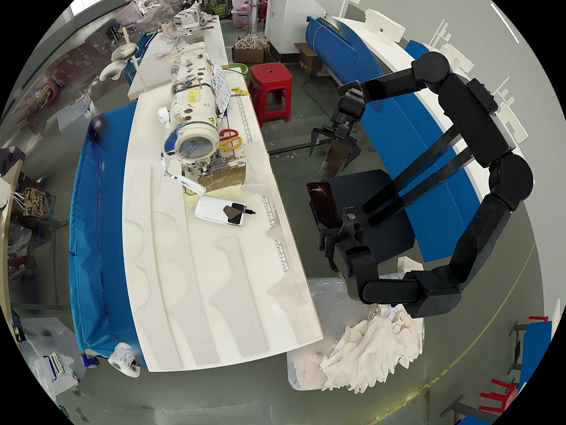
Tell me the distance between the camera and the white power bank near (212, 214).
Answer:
About 559 millimeters
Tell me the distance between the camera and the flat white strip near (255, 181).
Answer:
About 637 millimeters
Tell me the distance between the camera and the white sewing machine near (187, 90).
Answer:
About 454 millimeters
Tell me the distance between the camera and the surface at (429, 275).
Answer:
About 411 millimeters
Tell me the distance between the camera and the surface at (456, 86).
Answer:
About 346 millimeters
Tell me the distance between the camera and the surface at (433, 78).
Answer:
About 398 millimeters
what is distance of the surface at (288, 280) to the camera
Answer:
About 546 millimeters
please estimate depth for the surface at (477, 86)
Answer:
About 254 millimeters
